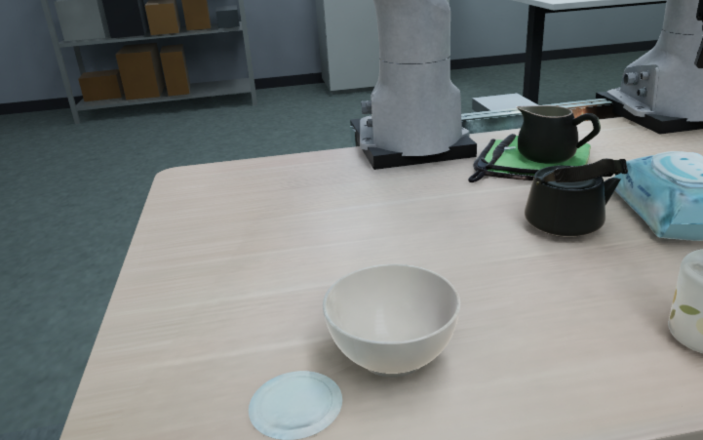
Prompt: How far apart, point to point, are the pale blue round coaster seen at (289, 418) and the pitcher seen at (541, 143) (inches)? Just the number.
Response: 22.8

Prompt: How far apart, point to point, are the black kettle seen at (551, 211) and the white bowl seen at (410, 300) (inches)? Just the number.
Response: 9.3

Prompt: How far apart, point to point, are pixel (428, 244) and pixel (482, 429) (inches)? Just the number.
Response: 11.4

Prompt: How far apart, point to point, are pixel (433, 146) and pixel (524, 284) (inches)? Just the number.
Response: 14.0

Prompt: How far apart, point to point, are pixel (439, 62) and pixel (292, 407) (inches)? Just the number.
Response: 23.0

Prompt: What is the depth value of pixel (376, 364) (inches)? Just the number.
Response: 18.4

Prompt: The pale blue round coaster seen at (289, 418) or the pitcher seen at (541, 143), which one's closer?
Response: pale blue round coaster

